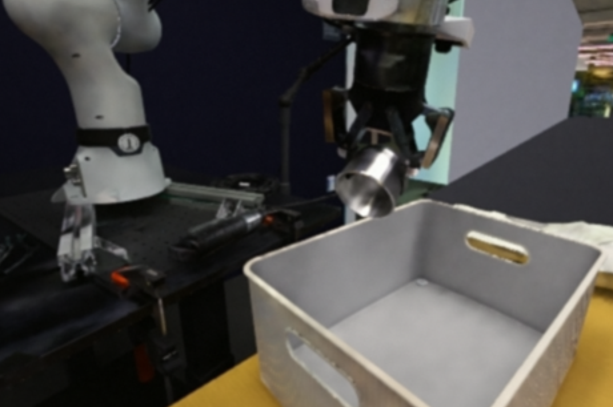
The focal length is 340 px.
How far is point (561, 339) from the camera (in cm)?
34.7
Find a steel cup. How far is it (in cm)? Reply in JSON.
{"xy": [368, 186], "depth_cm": 43.7}
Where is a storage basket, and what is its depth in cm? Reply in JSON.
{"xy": [359, 323], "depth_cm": 53.8}
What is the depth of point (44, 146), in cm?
129.3
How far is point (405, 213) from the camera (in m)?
0.609
